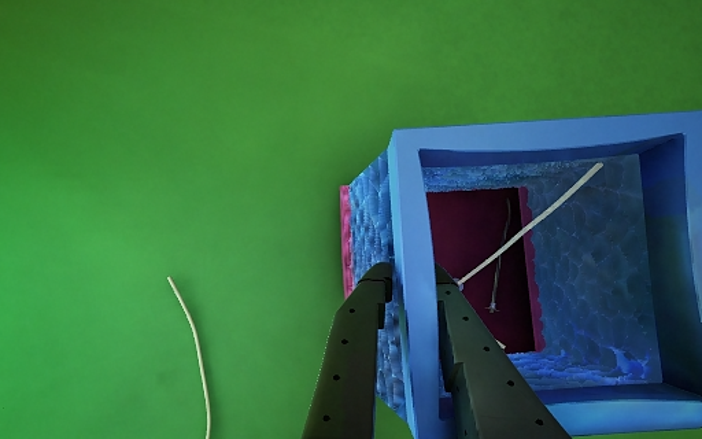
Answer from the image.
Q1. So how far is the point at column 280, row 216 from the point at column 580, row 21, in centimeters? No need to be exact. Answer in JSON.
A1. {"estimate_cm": 28}

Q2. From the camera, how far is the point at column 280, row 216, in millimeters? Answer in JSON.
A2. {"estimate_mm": 266}

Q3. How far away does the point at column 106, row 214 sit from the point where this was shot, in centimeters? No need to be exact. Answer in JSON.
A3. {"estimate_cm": 25}

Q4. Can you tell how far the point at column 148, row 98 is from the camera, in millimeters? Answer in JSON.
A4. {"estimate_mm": 260}

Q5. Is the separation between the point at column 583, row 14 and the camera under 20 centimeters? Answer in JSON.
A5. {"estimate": false}

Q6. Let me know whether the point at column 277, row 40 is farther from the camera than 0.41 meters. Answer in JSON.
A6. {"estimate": false}

